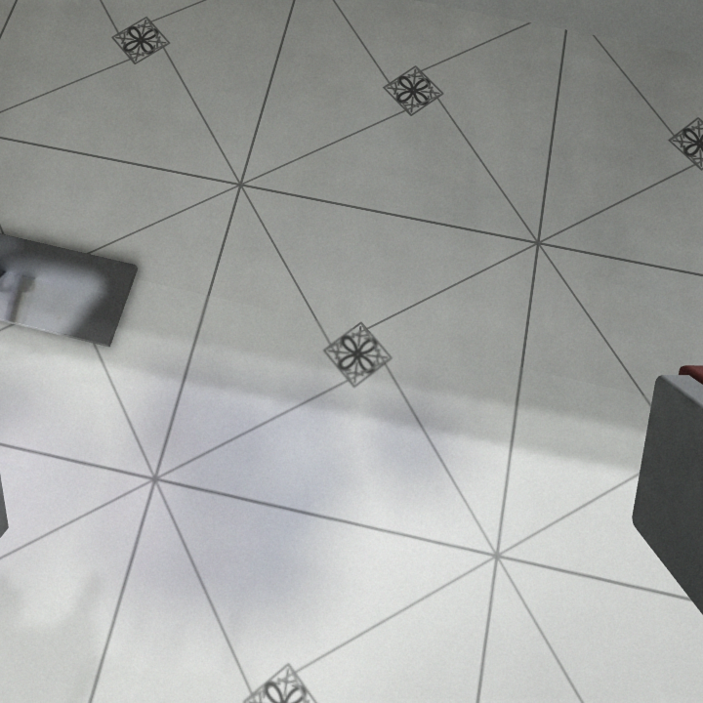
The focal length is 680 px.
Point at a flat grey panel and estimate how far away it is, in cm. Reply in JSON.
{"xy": [27, 268], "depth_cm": 101.1}
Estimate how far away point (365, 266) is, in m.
1.029
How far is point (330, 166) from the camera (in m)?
1.082
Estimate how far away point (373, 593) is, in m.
0.885
